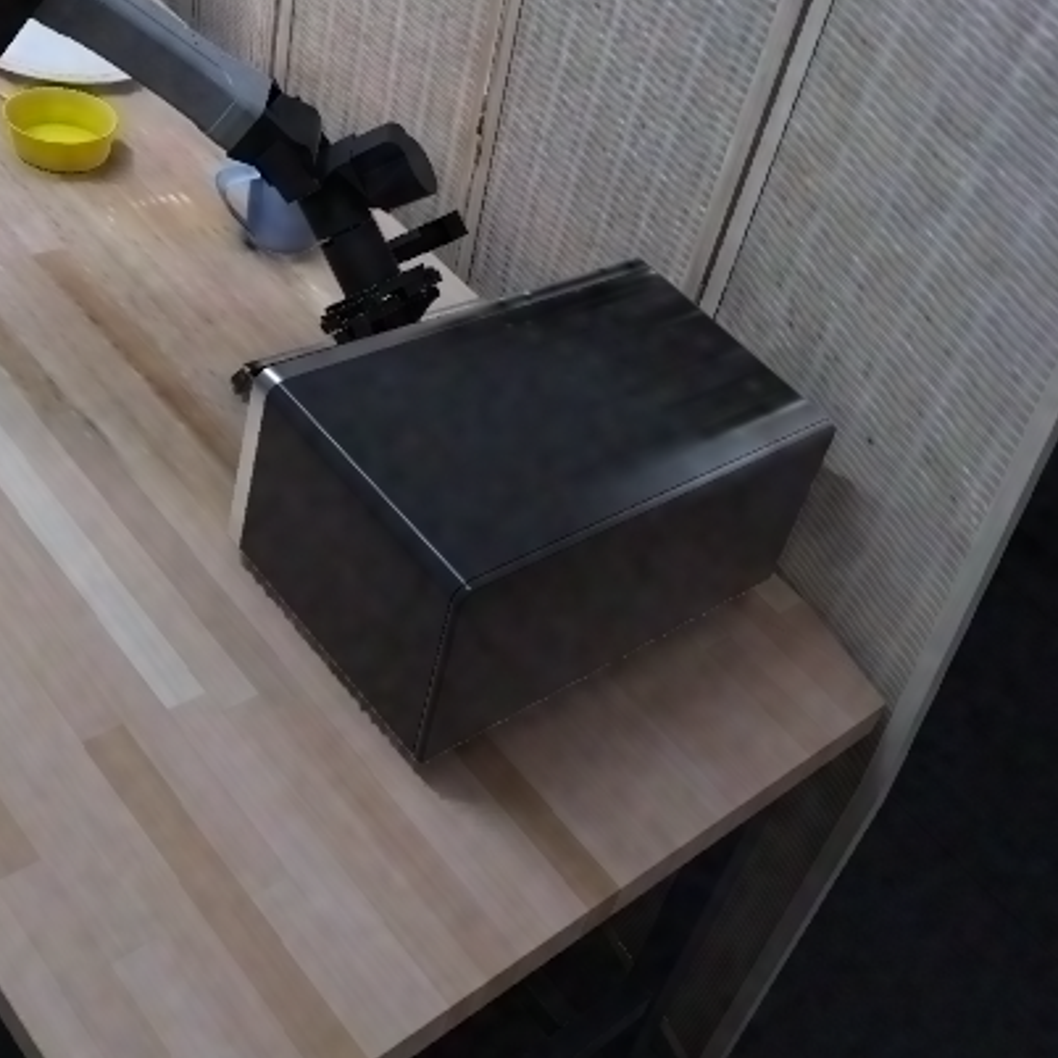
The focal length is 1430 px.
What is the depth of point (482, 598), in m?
1.02
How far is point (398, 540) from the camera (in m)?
1.03
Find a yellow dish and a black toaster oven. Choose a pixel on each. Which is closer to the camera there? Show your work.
Yellow dish: at (32, 117), depth ≈ 160.0 cm
Black toaster oven: at (417, 475), depth ≈ 106.7 cm
Depths: 106.7 < 160.0
Closer: black toaster oven
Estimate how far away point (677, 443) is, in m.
1.18
